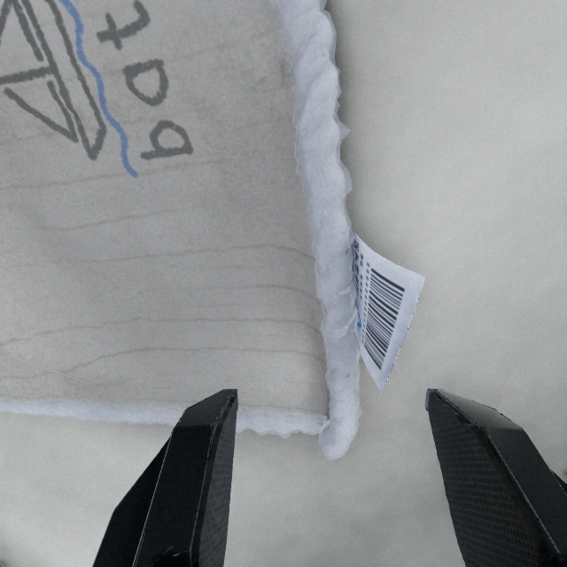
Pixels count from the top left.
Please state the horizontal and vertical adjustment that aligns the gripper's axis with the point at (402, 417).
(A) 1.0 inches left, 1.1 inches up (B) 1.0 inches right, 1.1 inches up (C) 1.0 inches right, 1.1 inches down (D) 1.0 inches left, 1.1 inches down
C
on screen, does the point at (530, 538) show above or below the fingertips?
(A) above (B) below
B
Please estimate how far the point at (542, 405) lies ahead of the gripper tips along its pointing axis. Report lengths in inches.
0.5 inches
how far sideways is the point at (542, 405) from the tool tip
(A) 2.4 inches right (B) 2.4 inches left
A
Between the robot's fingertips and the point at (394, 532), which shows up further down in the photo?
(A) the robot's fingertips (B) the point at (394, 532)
B
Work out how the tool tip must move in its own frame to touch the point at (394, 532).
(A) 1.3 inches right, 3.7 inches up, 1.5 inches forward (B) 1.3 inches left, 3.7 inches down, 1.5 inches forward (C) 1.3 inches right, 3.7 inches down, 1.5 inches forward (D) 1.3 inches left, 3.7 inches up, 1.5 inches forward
C
